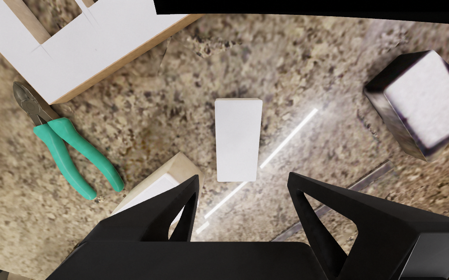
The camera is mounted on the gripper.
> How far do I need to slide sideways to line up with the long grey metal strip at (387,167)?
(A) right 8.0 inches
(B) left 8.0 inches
(A) right 8.0 inches
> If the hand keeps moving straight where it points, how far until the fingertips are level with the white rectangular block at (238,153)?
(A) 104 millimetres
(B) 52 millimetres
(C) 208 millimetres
(B) 52 millimetres
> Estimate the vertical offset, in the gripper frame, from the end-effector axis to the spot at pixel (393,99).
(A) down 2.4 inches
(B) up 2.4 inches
(B) up 2.4 inches
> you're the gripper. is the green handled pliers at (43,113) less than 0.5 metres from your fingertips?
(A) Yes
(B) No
(A) Yes
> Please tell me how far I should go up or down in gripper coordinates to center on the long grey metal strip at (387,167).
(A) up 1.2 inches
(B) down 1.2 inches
(B) down 1.2 inches
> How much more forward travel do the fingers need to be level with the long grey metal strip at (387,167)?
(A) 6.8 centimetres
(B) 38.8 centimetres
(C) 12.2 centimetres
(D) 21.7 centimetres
(A) 6.8 centimetres
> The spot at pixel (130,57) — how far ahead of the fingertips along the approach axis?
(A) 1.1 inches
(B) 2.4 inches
(B) 2.4 inches
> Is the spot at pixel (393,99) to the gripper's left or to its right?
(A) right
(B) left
(A) right
